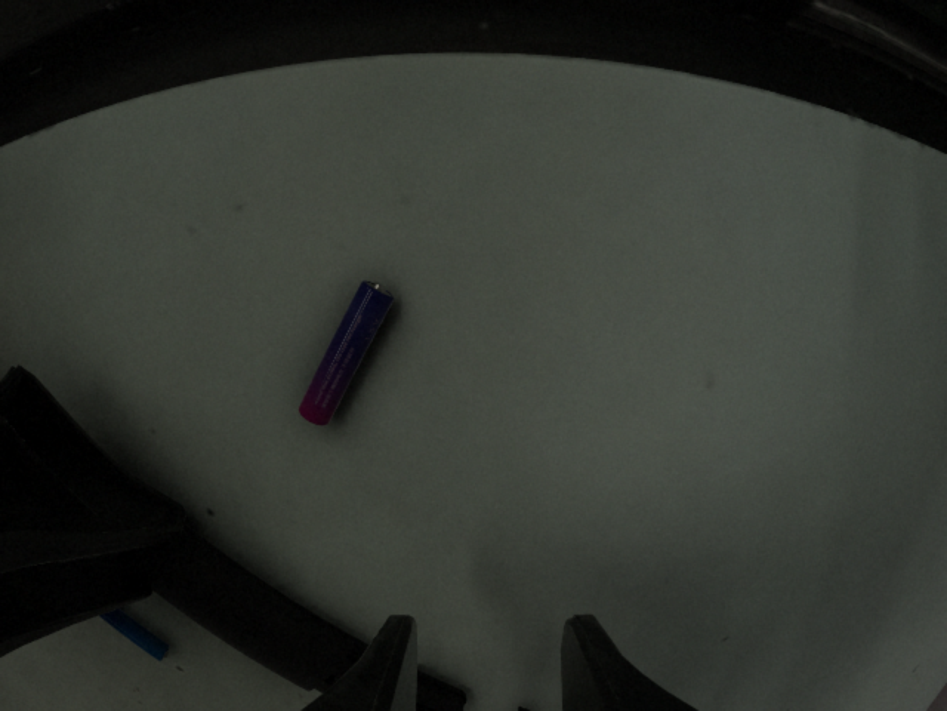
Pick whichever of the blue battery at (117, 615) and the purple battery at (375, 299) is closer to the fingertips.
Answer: purple battery
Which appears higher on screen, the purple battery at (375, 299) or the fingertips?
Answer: the purple battery at (375, 299)
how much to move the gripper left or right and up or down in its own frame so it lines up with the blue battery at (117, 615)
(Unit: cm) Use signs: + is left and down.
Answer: [+16.9, +3.7]
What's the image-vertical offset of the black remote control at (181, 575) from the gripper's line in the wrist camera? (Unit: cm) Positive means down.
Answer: -0.2
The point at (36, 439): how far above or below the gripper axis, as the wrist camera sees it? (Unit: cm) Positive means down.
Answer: -5.0
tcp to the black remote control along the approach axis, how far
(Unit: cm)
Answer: 3.7
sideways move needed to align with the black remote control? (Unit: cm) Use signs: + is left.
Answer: +11.0
